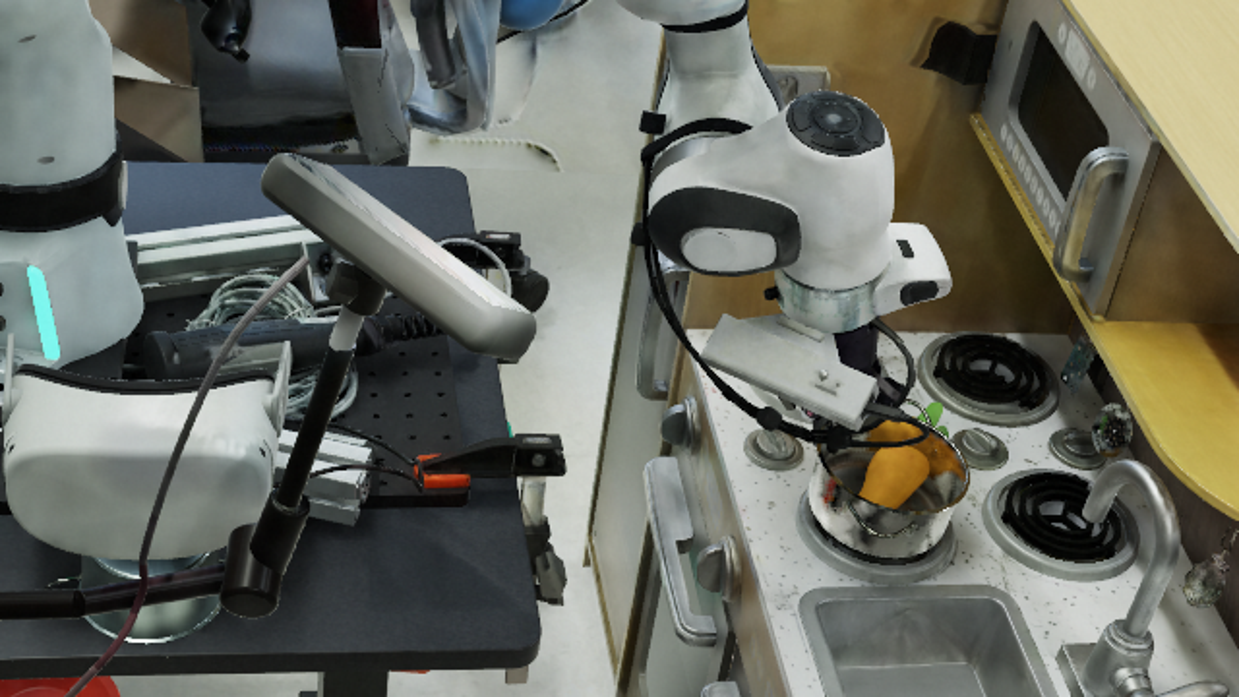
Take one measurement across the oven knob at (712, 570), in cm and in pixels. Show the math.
Actual span ~ 4.2 cm
Endpoints: (712, 544), (712, 591)
Apparent span = 591 - 544 = 47 px
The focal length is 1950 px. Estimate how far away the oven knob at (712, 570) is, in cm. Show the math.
Depth = focal length * actual span / apparent span = 1950 * 4.2 / 47 = 174.3 cm
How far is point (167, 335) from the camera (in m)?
1.400
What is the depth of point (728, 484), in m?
1.680
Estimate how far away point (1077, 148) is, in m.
1.548
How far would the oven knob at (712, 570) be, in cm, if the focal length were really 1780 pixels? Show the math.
Depth = focal length * actual span / apparent span = 1780 * 4.2 / 47 = 159.1 cm
